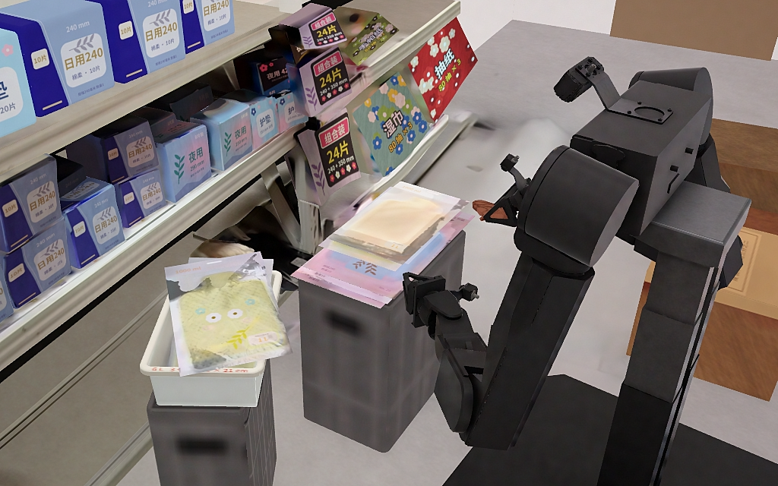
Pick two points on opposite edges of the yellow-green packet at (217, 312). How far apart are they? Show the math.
Physical span ≈ 19.1 cm
Opposite edges: (172, 322), (276, 300)
Span in pixels = sqrt((276 - 172)^2 + (322 - 300)^2) = 106 px
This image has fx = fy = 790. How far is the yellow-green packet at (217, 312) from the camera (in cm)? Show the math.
Distance from the camera = focal length * physical span / span in pixels = 790 * 19.1 / 106 = 142.3 cm
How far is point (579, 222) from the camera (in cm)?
92.5
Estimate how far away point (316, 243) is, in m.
2.17
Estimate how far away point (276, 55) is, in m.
1.83
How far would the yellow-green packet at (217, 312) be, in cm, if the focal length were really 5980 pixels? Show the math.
Distance from the camera = focal length * physical span / span in pixels = 5980 * 19.1 / 106 = 1077.5 cm
